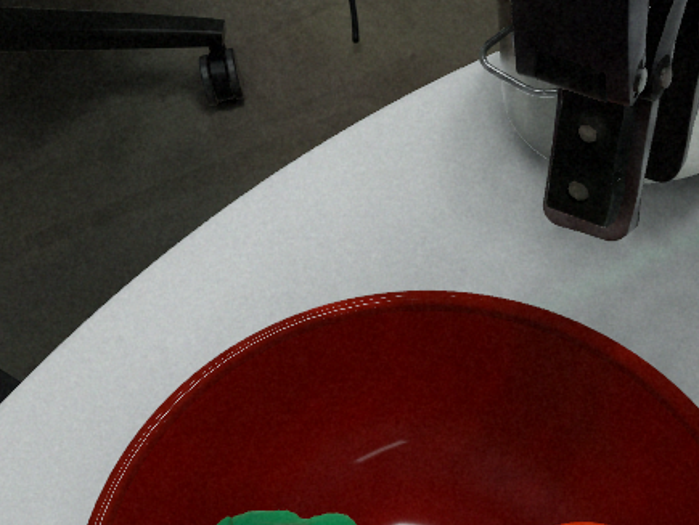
The distance from the camera to the spot at (x=470, y=451) is 36.1 centimeters.
The distance from the camera to the spot at (x=582, y=74) is 25.6 centimeters.
The distance from the camera to the spot at (x=452, y=185) is 44.1 centimeters.
The distance from the camera to the spot at (x=511, y=342) is 34.4 centimeters.
The distance from the camera to the spot at (x=487, y=522) is 35.7 centimeters.
The distance from the camera to the spot at (x=368, y=4) is 155.3 centimeters.
